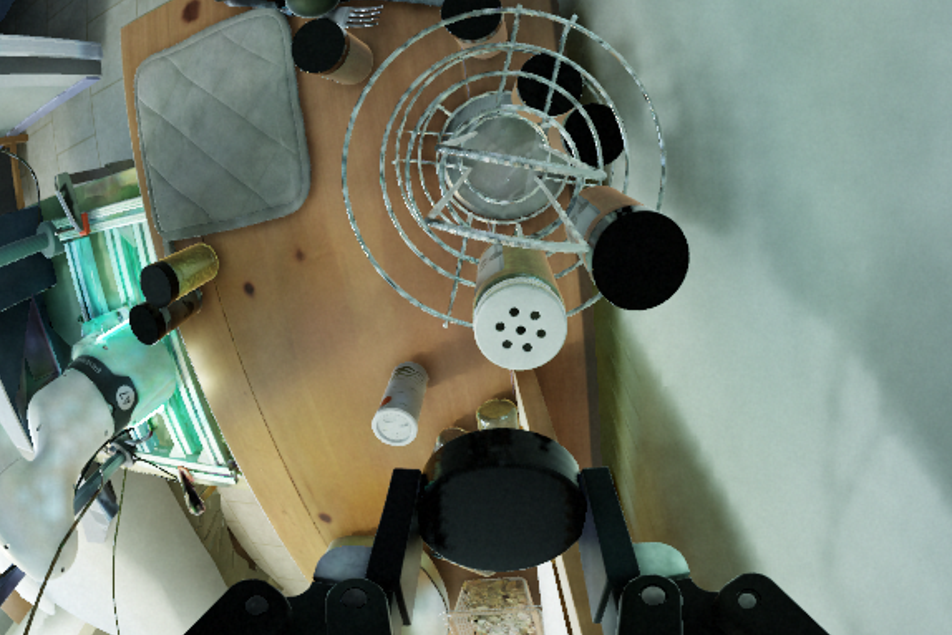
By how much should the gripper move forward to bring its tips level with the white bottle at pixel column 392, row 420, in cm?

23.6 cm

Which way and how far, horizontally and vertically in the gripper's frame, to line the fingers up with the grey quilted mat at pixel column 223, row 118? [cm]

26.9 cm left / 12.7 cm up

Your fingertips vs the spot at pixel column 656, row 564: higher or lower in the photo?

higher

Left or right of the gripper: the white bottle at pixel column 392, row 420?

left

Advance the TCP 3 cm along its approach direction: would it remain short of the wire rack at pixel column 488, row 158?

yes

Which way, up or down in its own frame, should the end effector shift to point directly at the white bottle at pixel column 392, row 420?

down

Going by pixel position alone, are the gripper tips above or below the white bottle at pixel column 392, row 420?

below

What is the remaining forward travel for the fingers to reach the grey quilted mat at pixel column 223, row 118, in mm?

318 mm

